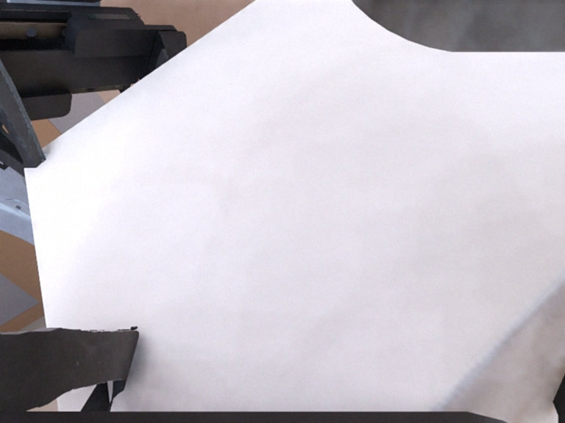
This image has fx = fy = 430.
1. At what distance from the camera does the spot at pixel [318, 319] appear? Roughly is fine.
roughly 8 cm
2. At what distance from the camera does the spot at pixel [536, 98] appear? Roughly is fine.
roughly 10 cm
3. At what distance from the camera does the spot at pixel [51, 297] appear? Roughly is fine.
roughly 12 cm
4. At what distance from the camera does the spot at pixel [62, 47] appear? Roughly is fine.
roughly 27 cm
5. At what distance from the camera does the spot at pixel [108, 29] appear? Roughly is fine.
roughly 26 cm
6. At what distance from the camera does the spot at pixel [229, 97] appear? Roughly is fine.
roughly 17 cm
